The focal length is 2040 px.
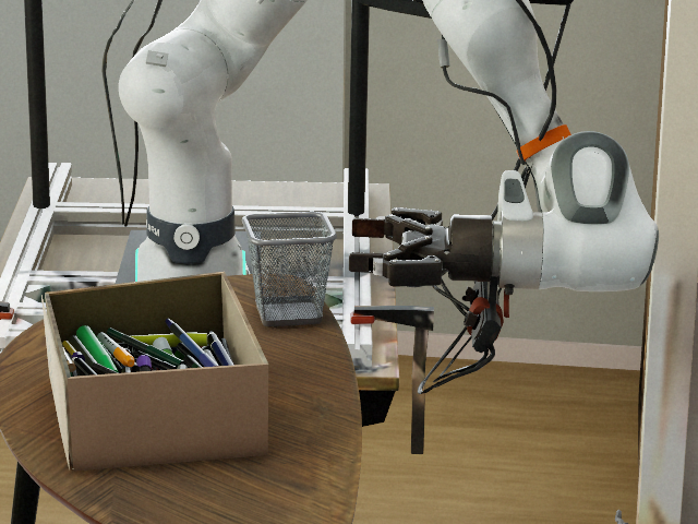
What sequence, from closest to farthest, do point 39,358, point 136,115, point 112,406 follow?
point 112,406 → point 39,358 → point 136,115

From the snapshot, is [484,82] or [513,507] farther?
[513,507]

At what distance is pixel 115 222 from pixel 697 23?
3.252ft

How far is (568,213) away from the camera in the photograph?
2282 millimetres

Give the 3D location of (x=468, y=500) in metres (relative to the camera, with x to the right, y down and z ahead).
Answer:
(0.243, 0.485, 4.145)

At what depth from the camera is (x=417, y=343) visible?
2.797 meters

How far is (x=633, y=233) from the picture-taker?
228.3 cm

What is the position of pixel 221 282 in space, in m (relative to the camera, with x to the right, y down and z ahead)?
(-0.138, 0.022, 2.207)

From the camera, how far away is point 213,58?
2.603 m

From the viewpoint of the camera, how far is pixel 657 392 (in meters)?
3.537

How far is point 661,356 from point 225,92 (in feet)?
3.864

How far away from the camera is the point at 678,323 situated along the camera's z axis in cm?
348.6

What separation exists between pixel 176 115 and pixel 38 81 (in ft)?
1.950

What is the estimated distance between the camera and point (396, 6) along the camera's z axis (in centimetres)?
295.8

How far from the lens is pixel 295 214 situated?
237.6 cm

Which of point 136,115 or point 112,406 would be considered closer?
point 112,406

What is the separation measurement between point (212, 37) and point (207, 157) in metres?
0.155
